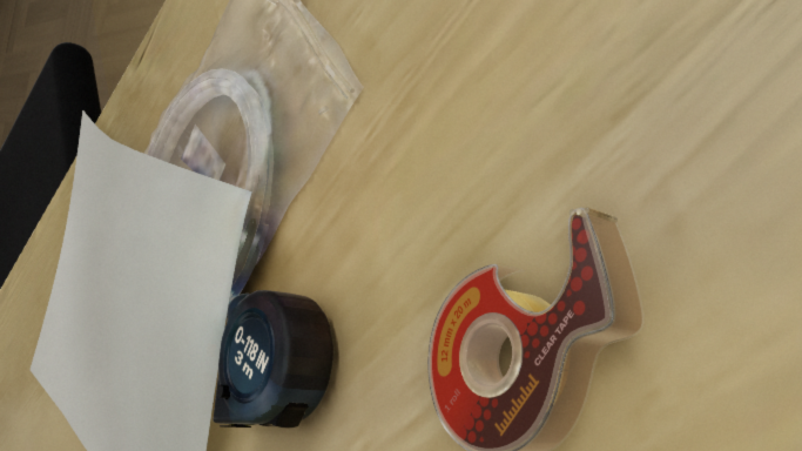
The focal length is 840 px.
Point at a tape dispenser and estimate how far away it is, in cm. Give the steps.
Position in the image: (564, 347)
Endpoints: (455, 442), (611, 215)
Span in pixels = √((611 − 455)² + (442 − 215)²) = 275 px
True span ≈ 9.5 cm
Depth = focal length × true span / span in pixels = 840 × 9.5 / 275 = 29.0 cm
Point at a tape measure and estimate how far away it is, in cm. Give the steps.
Position in the image: (295, 365)
Endpoints: (269, 426), (282, 292)
Span in pixels = √((282 − 269)² + (426 − 292)²) = 135 px
True span ≈ 5.9 cm
Depth = focal length × true span / span in pixels = 840 × 5.9 / 135 = 36.7 cm
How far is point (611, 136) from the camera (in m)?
0.28
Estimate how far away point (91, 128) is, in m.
0.60
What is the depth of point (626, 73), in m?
0.28
